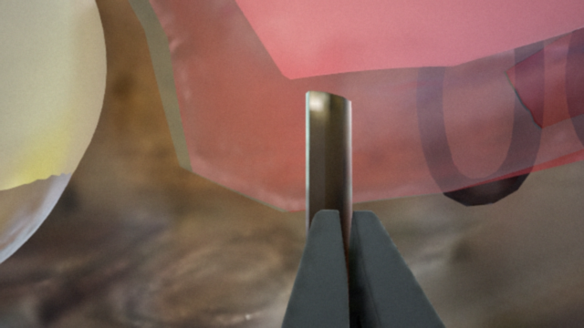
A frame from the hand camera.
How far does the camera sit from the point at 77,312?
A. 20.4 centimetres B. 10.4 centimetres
A.
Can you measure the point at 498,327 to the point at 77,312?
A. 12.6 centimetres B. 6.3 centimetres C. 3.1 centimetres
A.
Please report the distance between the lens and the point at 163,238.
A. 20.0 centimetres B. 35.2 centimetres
A.
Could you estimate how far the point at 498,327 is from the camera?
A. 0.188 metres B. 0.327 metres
A.
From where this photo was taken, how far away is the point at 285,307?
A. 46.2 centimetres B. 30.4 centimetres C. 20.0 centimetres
C.
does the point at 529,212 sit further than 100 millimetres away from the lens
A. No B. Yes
B.
